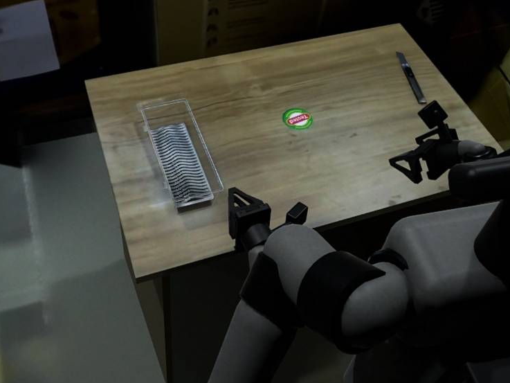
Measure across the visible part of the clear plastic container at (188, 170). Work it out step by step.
Actual size ~ 11.4 cm
Opposite edges: (159, 163), (205, 144)
Apparent size = sqrt((205 - 159)**2 + (163 - 144)**2) = 50 px
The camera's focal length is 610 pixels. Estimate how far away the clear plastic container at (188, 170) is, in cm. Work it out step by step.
Distance = focal length * actual size / apparent size = 610 * 11.4 / 50 = 139.1 cm
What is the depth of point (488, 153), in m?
1.080
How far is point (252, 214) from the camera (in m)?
1.066
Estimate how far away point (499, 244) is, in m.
0.598
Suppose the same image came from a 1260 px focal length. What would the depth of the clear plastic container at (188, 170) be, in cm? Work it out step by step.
Distance = focal length * actual size / apparent size = 1260 * 11.4 / 50 = 287.3 cm
